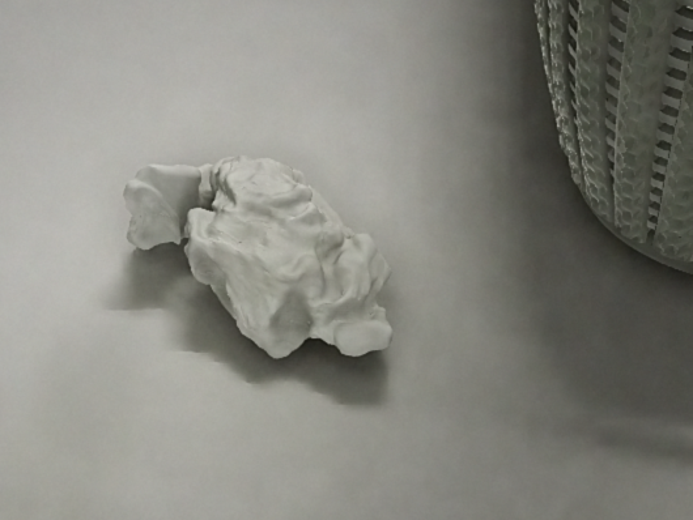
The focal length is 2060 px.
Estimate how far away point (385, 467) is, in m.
0.365
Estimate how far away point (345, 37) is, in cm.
43.2
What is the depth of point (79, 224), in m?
0.400
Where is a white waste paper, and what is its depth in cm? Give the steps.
Location: (331, 294)
Edges: (165, 165), (386, 346)
Size in pixels = √((386 − 165)² + (346 − 165)²) = 286 px
Actual size ≈ 5.1 cm
Depth = focal length × actual size ÷ size in pixels = 2060 × 5.1 ÷ 286 = 36.7 cm
